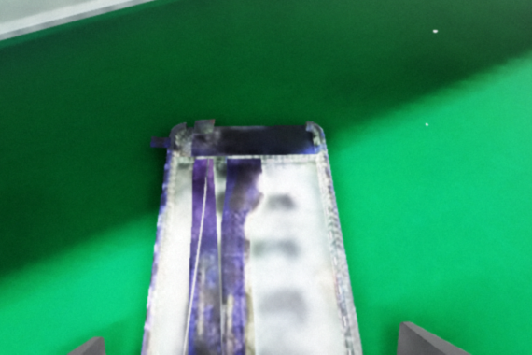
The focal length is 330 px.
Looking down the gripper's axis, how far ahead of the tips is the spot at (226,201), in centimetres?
about 5.0cm
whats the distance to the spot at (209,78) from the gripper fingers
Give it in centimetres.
about 13.8cm
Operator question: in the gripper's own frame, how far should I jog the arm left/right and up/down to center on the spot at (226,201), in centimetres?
1.0cm to the left, 2.8cm up
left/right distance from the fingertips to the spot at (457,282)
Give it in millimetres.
83mm to the right
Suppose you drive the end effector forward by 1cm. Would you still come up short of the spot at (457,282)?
yes
